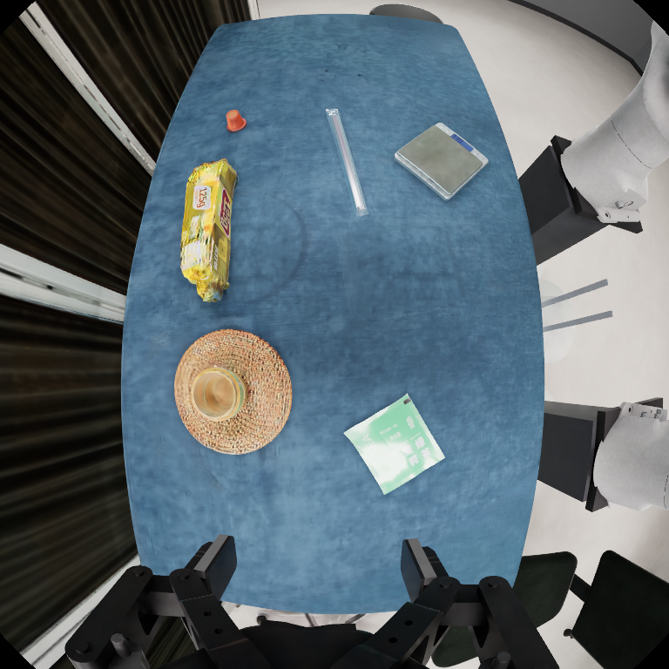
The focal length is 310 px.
The vector from pixel (291, 266) to the kitchen scale at (455, 155) has a length of 294 millimetres.
The vector from the yellow biscuit pack at (212, 241) to pixel (402, 267) has a length of 236 millimetres.
The vector from the clear wrapped straw at (351, 186) to the green sachet at (399, 440) has a length of 329 millimetres.
